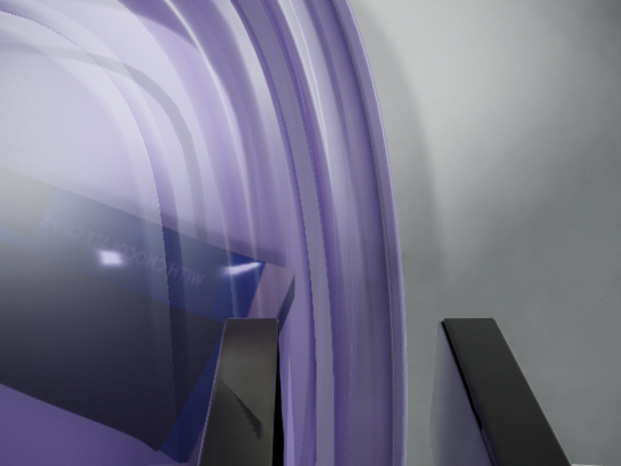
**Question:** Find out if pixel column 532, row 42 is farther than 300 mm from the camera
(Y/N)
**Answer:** N

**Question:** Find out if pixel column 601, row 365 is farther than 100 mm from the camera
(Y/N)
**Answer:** Y

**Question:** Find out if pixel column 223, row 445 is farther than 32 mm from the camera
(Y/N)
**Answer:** Y

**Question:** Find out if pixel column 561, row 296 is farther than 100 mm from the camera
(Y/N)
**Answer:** Y

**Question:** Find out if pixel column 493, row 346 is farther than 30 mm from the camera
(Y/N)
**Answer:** Y

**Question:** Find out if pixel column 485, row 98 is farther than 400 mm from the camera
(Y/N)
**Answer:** N

